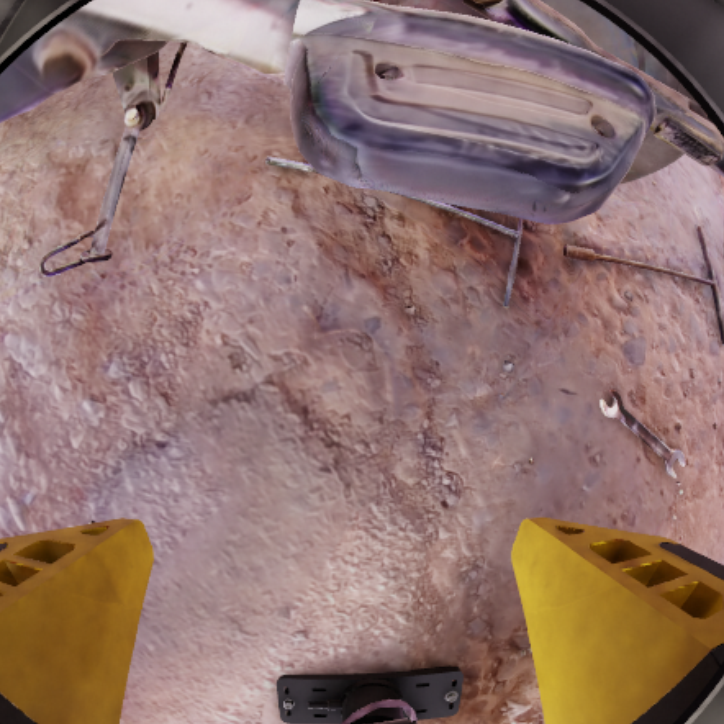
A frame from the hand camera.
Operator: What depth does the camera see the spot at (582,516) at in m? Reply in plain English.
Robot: The camera is 0.386 meters from the spot at (582,516).
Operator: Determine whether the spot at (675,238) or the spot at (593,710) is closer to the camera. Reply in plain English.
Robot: It looks like the spot at (593,710) is nearer.
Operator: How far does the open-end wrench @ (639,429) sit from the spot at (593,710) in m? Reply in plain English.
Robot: Just about 0.450 meters.
